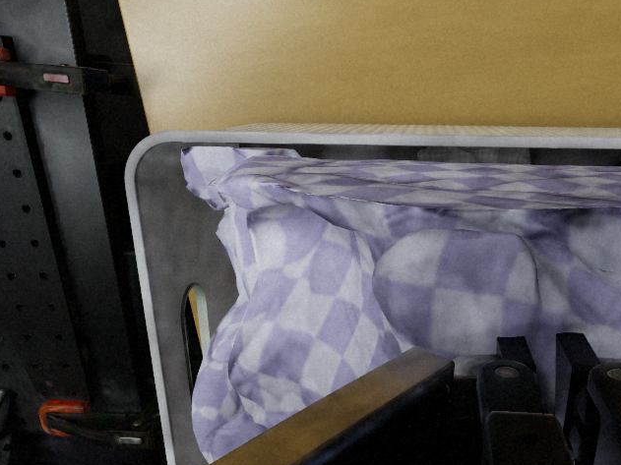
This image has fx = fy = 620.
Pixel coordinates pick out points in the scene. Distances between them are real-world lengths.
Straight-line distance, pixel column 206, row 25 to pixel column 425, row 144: 22.8 cm.
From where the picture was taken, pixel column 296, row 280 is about 20.5 cm away.
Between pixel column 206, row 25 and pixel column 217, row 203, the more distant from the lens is pixel column 206, row 25.
